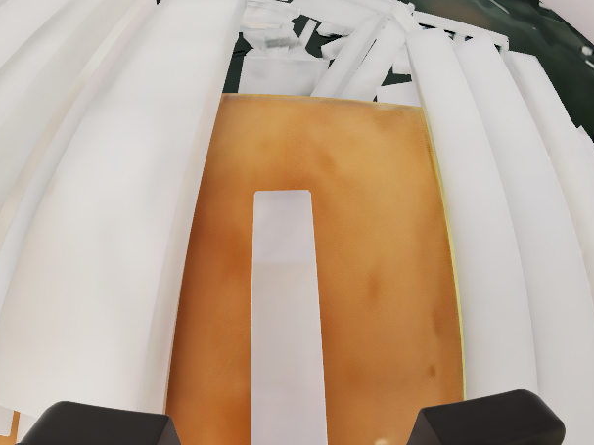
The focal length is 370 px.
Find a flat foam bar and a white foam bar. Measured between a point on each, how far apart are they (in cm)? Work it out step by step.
Flat foam bar: at (61, 303), depth ≈ 15.8 cm
White foam bar: at (288, 354), depth ≈ 14.4 cm
Offset across the image ≈ 11.3 cm
Depth offset = 15.8 - 14.4 = 1.4 cm
Total distance = √(offset across the image² + depth offset²) = √(11.3² + 1.4²) = 11.4 cm
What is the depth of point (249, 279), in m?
0.233
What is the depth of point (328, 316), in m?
0.218
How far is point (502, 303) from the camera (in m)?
0.225
